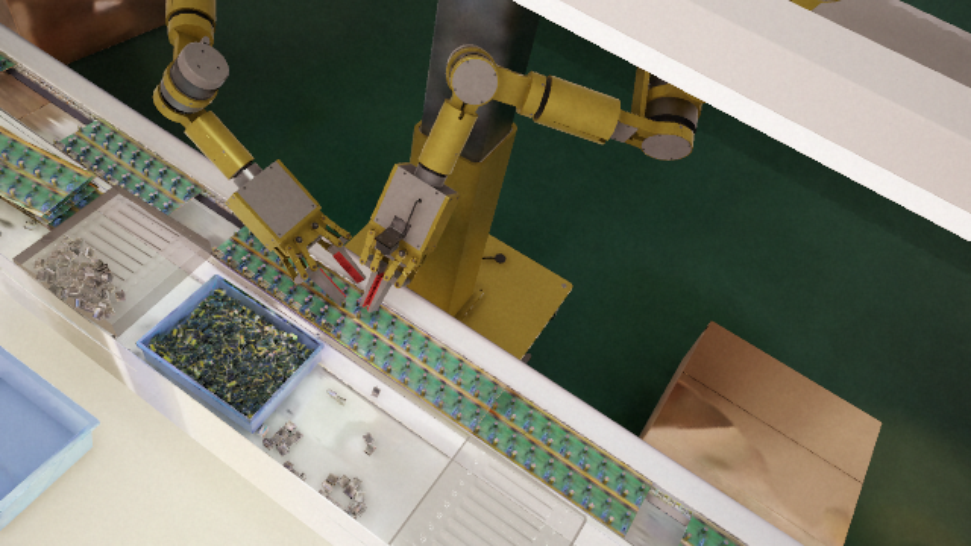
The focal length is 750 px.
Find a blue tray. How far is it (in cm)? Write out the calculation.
Position in the image: (202, 293)
Edges: (174, 308), (291, 391)
Size in pixels = √((291 − 174)² + (391 − 308)²) = 143 px
Real size ≈ 19.9 cm
Distance from the camera = focal length × real size / size in pixels = 750 × 19.9 / 143 = 104.4 cm
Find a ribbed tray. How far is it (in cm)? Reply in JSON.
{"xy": [106, 228], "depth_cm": 109.7}
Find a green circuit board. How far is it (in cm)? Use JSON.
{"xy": [88, 144], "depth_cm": 123.4}
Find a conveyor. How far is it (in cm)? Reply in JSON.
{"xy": [395, 301], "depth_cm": 114.4}
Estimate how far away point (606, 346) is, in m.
2.072
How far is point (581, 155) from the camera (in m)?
2.530
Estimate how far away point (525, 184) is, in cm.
240.1
